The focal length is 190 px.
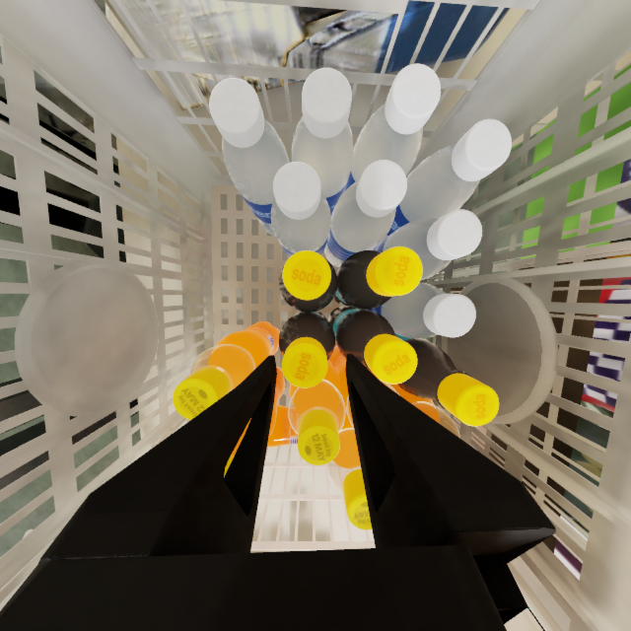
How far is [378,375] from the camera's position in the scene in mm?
111

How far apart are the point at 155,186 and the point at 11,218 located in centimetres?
11.3

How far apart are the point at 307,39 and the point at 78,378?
0.41 m

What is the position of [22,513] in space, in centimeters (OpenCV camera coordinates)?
(-16.0, 10.8, 10.2)

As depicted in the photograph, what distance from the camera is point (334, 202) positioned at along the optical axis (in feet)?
0.62

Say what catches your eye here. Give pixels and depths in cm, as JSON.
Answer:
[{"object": "white drink crate", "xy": [113, 321], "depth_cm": 14.6}]

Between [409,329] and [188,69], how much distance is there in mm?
252

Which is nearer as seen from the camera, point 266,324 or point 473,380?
point 473,380

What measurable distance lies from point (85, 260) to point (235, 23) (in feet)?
0.94

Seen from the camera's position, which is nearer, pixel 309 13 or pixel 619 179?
pixel 619 179

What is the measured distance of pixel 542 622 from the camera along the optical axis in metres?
0.12

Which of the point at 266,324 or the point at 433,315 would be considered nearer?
the point at 433,315

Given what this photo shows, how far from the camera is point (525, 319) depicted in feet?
0.40

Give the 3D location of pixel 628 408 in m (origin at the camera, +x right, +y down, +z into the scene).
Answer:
(0.136, 0.040, 0.081)

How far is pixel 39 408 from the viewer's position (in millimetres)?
107

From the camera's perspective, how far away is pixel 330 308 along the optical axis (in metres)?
0.29

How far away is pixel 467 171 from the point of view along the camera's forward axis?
0.395 feet

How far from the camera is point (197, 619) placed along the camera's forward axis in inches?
1.00
